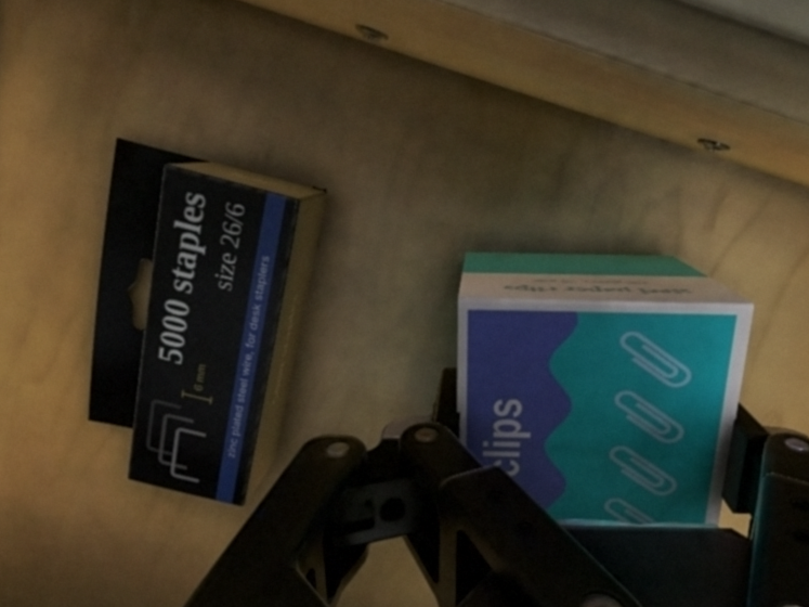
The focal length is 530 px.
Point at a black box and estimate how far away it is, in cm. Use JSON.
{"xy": [191, 407], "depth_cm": 17.1}
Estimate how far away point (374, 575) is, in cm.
22.3
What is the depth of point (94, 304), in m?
0.20
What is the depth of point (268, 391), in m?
0.17
